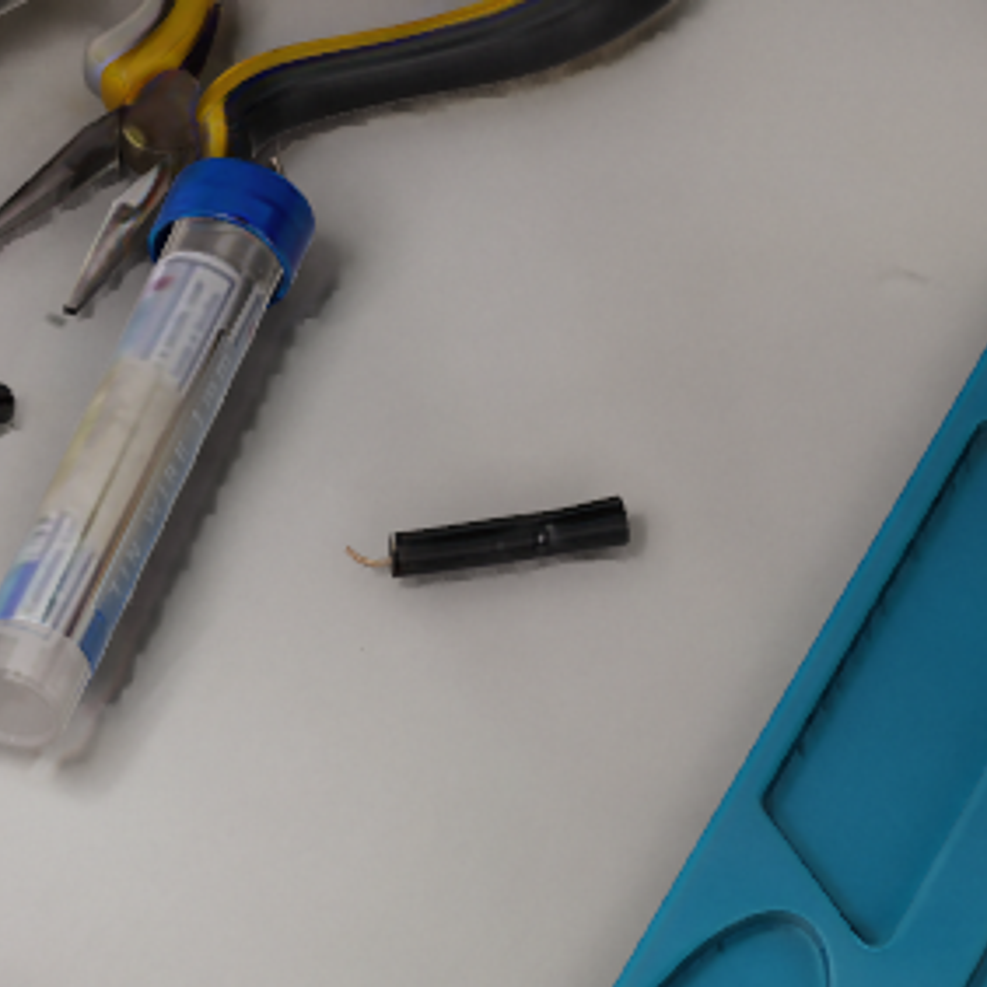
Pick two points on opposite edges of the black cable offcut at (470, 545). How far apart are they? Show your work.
Physical size: about 3.8 cm
Edge pixels: (362, 563), (626, 520)
Size in pixels = sqrt((626 - 362)^2 + (563 - 520)^2) = 267 px
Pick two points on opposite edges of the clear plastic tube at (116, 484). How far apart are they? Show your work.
Physical size: about 1.7 cm
Edge pixels: (61, 458), (171, 510)
Size in pixels = sqrt((171 - 61)^2 + (510 - 458)^2) = 122 px
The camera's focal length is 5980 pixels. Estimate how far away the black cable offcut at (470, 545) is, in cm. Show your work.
Depth = focal length * physical size / size in pixels = 5980 * 3.8 / 267 = 85.1 cm
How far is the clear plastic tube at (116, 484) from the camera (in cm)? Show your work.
Depth = focal length * physical size / size in pixels = 5980 * 1.7 / 122 = 83.3 cm
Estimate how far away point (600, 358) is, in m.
0.87
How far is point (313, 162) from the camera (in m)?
0.89
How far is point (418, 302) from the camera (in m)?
0.88
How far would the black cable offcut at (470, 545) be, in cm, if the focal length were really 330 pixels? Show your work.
Depth = focal length * physical size / size in pixels = 330 * 3.8 / 267 = 4.7 cm
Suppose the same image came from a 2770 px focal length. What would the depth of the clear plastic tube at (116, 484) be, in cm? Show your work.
Depth = focal length * physical size / size in pixels = 2770 * 1.7 / 122 = 38.6 cm
